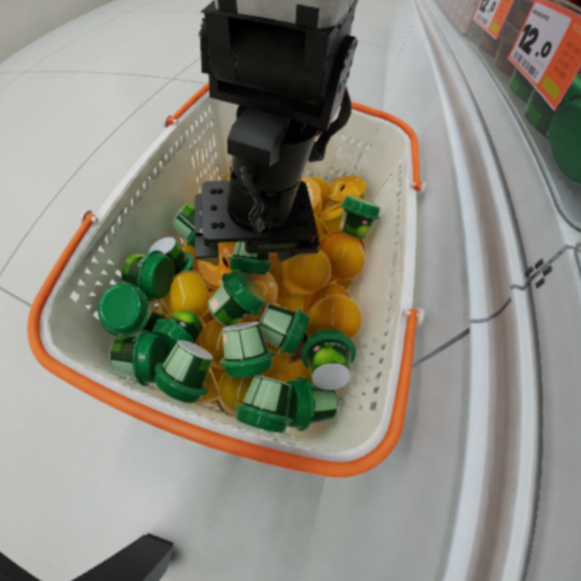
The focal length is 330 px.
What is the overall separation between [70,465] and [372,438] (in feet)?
1.44

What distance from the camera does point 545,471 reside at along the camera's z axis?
3.90 inches

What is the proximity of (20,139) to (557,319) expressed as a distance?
1.16m

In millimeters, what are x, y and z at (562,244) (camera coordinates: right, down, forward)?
(136, -20, 127)

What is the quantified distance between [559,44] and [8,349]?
30.54 inches

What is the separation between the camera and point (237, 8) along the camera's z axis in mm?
113

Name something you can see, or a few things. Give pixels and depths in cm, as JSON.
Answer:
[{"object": "green jelly cup", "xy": [229, 304], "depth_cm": 35.0}]

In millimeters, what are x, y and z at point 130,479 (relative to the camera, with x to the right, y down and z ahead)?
(-228, 271, 388)

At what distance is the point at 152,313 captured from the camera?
39.4 centimetres

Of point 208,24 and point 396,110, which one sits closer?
point 208,24

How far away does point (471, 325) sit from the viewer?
0.656 feet

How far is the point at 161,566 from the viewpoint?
28.2 cm

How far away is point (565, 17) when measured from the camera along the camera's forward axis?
10.3 cm

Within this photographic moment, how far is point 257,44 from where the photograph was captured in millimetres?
135

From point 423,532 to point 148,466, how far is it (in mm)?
380

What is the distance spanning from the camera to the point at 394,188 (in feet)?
1.41

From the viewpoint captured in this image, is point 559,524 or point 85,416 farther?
point 85,416
